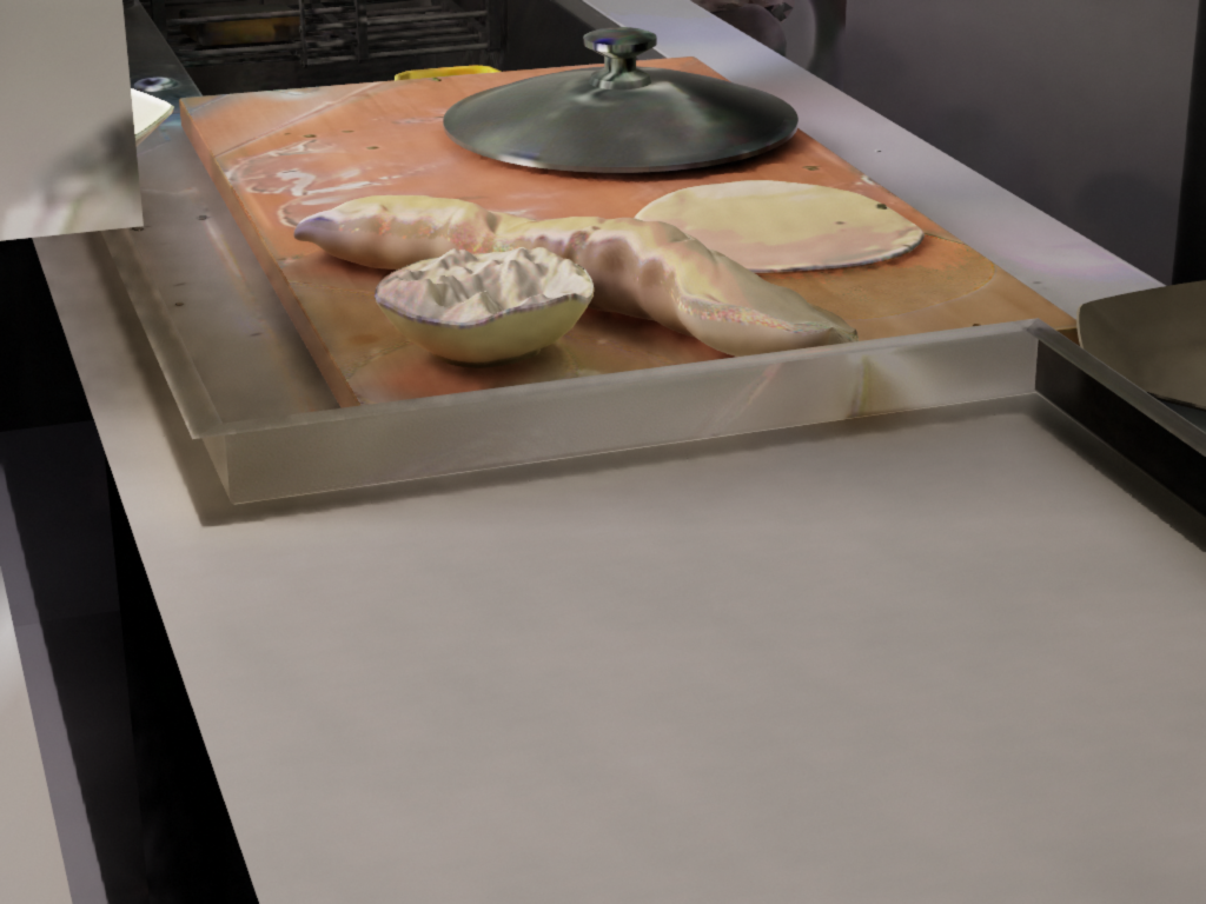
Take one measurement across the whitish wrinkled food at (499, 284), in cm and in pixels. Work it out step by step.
Physical size ≈ 11.2 cm
Edge pixels: (378, 286), (591, 283)
Size in the image = √((591 − 378)² + (286 − 283)²) = 213 px
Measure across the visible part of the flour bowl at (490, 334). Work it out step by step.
Physical size ≈ 9.8 cm
Edge pixels: (396, 328), (585, 310)
Size in the image = √((585 − 396)² + (328 − 310)²) = 190 px
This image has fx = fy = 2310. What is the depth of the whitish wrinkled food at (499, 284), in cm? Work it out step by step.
Distance from the camera = focal length × physical size ÷ size in the image = 2310 × 11.2 ÷ 213 = 121.5 cm
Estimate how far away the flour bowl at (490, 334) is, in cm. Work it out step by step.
Distance from the camera = focal length × physical size ÷ size in the image = 2310 × 9.8 ÷ 190 = 119.1 cm
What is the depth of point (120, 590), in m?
1.85
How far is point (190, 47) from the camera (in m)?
2.25
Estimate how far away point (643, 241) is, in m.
1.26
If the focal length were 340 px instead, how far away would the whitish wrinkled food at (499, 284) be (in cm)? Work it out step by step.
Distance from the camera = focal length × physical size ÷ size in the image = 340 × 11.2 ÷ 213 = 17.9 cm
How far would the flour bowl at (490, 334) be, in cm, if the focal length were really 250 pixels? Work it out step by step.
Distance from the camera = focal length × physical size ÷ size in the image = 250 × 9.8 ÷ 190 = 12.9 cm
